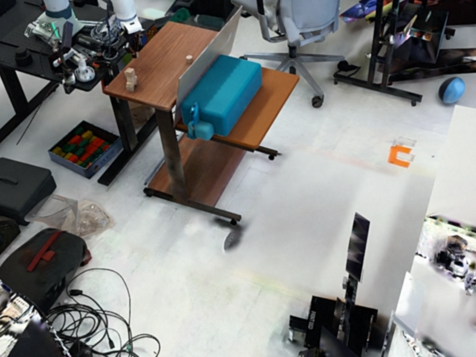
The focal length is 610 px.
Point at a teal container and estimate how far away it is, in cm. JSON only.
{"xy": [211, 97], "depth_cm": 267.5}
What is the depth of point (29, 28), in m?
3.109
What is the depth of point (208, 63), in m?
2.812
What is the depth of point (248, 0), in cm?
354.9
